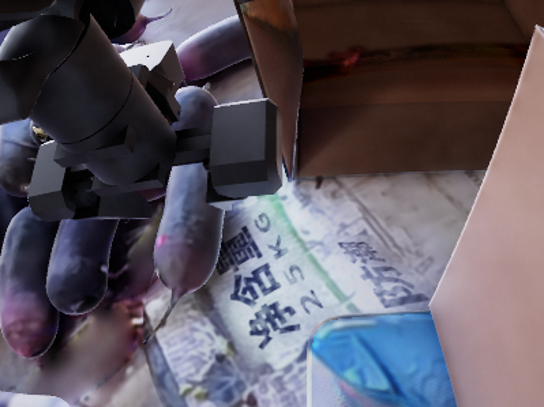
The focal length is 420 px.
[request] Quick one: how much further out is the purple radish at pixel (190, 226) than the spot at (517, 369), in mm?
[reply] about 224 millimetres
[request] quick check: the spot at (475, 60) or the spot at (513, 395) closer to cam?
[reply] the spot at (513, 395)
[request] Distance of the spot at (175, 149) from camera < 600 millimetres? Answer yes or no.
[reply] yes
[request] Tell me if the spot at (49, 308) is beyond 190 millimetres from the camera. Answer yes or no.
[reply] yes
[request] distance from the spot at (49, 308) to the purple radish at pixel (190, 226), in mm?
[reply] about 157 millimetres
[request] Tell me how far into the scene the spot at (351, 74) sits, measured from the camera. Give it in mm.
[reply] about 464 millimetres
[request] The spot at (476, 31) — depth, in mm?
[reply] about 478 millimetres
